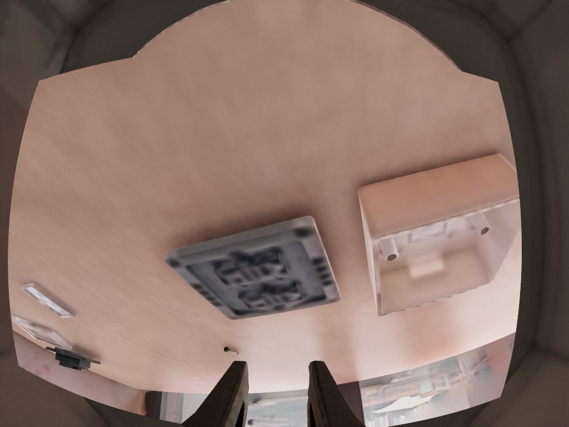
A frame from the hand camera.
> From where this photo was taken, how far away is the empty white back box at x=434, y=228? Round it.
I'd estimate 16 cm.
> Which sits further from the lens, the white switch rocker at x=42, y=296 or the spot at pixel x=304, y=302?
Farther: the white switch rocker at x=42, y=296
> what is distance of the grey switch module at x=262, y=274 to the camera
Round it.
About 15 cm from the camera.
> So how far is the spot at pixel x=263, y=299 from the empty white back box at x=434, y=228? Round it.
~11 cm
